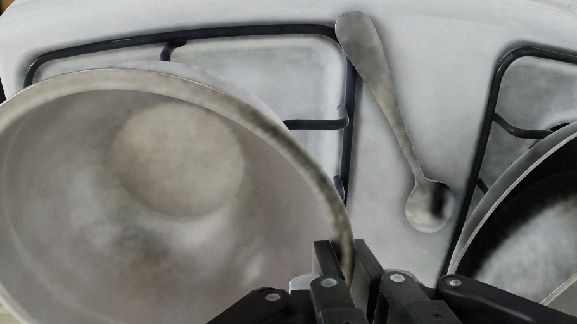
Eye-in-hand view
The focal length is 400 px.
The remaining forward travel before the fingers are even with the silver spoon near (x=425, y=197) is 11 cm.
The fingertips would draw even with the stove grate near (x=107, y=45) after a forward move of 9 cm.
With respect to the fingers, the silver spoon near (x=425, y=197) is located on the right.
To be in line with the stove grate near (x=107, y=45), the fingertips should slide 13 cm to the left.
